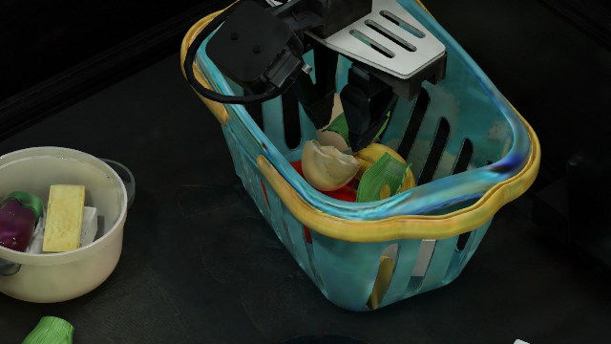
Question: Where along the depth axis is the green leaf seen at (390,167), counting from the camera? Answer in centimetres. Answer in a sentence.
Answer: In this image, the depth of the green leaf seen at (390,167) is roughly 180 centimetres.

Question: Calculate the distance from the green leaf seen at (390,167) to the blue basket seen at (334,270). Answer in centimetres. Answer in a sentence.
Answer: The distance of the green leaf seen at (390,167) from the blue basket seen at (334,270) is about 13 centimetres.

Question: What's the distance from my viewpoint to the blue basket seen at (334,270)? Answer in centimetres. Answer in a sentence.
Answer: The distance between the camera and the blue basket seen at (334,270) comes out to 170 centimetres.

Question: Looking at this photo, what's the depth of the spot at pixel (431,292)? Answer in centimetres. Answer in a sentence.
Answer: The camera sees the spot at pixel (431,292) at a depth of 177 centimetres.

Question: So how far away from us is the spot at pixel (312,141) in this picture? Answer in centimetres. Answer in a sentence.
Answer: The z-distance from the camera to the spot at pixel (312,141) is 181 centimetres.

Question: Would the spot at pixel (137,190) be more than 300 centimetres from the camera in this shot?
Answer: no

